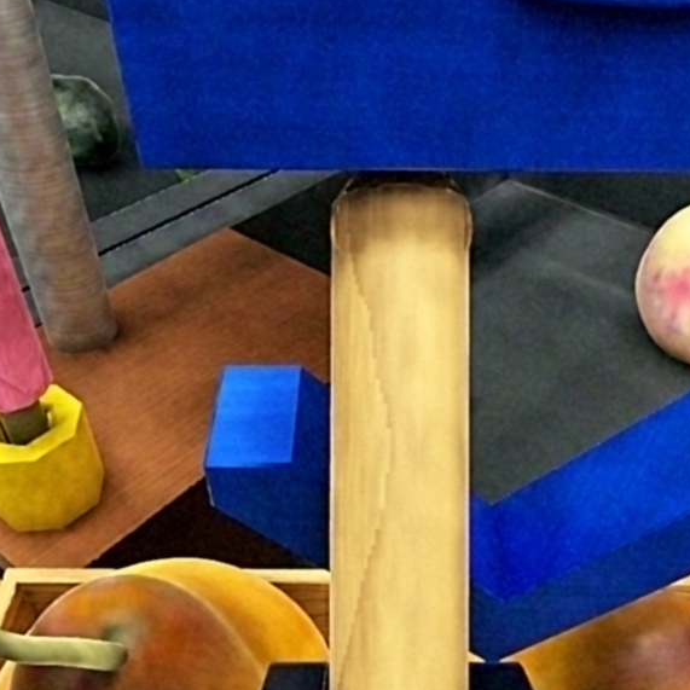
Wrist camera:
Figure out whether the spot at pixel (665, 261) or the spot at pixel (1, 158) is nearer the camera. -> That's the spot at pixel (1, 158).
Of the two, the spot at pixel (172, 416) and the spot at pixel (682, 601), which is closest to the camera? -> The spot at pixel (682, 601) is closer.
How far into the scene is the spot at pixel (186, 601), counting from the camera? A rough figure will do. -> I'd estimate 12 centimetres.
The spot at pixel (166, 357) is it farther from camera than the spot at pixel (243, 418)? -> yes
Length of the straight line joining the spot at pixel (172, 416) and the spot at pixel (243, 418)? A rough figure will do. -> That's roughly 21 centimetres.
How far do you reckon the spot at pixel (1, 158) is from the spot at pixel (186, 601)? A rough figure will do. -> That's roughly 18 centimetres.
